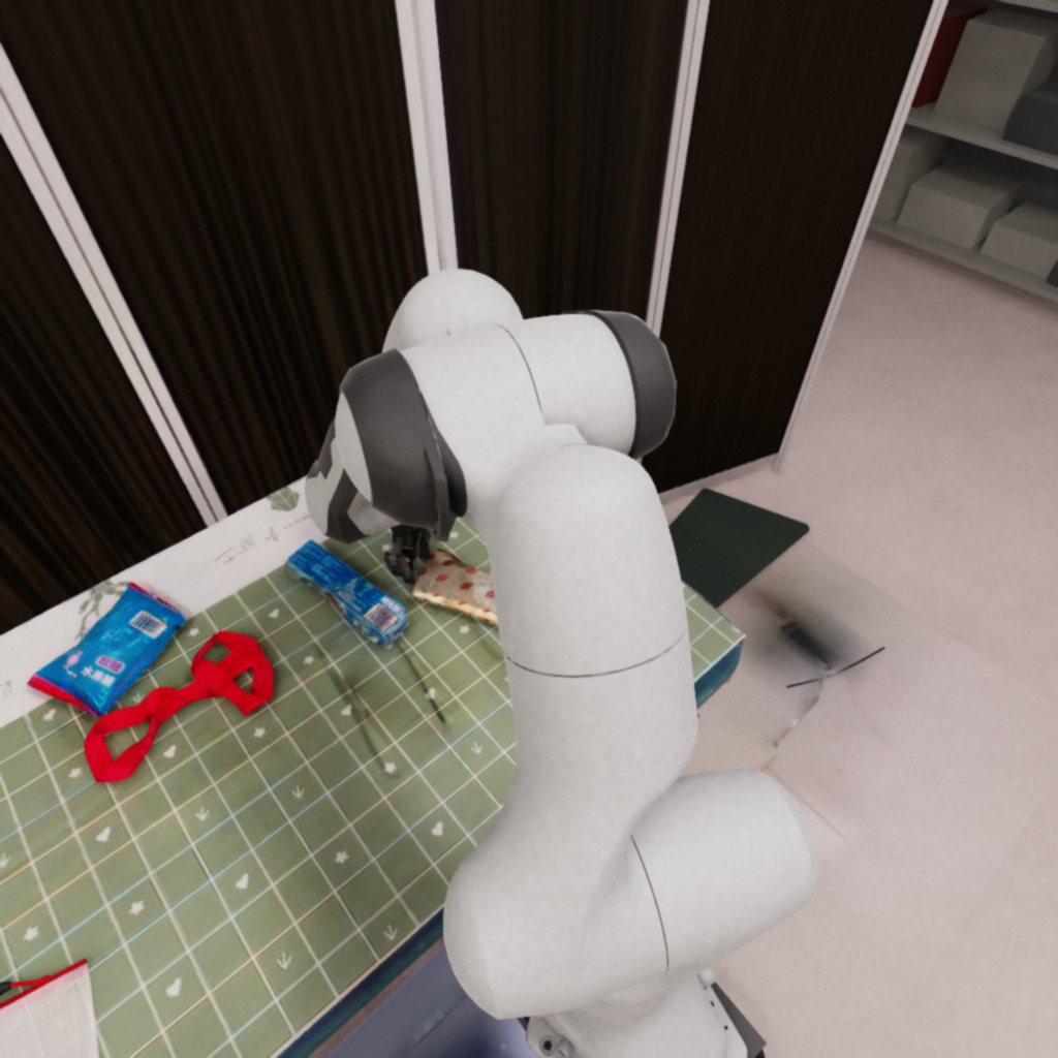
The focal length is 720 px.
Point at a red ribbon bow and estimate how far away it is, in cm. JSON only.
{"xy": [212, 681], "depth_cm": 95.4}
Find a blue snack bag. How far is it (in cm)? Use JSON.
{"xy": [124, 648], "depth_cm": 97.1}
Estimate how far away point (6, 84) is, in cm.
91.4
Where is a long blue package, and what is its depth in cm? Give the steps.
Position in the image: (367, 618)
Opposite edges: (336, 607), (361, 576)
Apparent size = √((361 − 336)² + (607 − 576)²) = 40 px
Physical size ≈ 5.8 cm
Depth = focal length × physical size / apparent size = 720 × 5.8 / 40 = 104.4 cm
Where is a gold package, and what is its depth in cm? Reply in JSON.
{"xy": [445, 570], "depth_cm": 106.2}
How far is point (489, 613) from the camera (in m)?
1.02
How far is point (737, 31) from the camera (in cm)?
123.6
